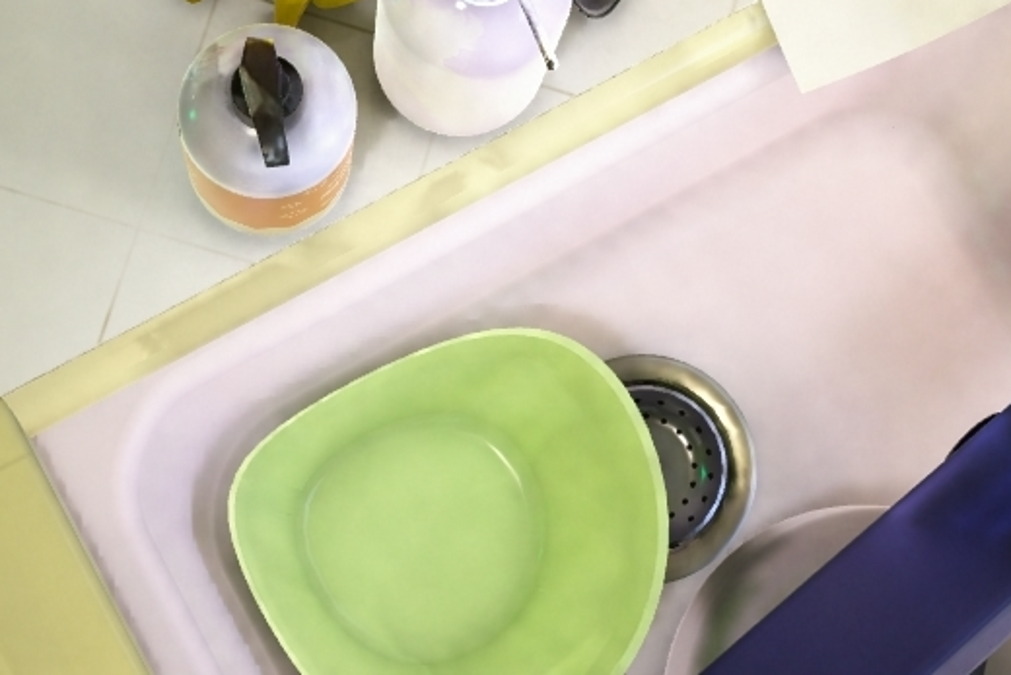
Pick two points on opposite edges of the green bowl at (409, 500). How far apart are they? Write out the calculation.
Physical size ~ 20.0 cm
Opposite edges: (227, 500), (666, 500)
Apparent size = 666 - 227 = 439 px
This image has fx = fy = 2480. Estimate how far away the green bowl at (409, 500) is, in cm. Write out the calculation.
Depth = focal length * physical size / apparent size = 2480 * 20.0 / 439 = 113.0 cm
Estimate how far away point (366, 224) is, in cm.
105.1
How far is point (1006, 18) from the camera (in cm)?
115.4
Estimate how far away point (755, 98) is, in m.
1.132
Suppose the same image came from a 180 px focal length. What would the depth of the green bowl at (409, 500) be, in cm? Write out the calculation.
Depth = focal length * physical size / apparent size = 180 * 20.0 / 439 = 8.2 cm
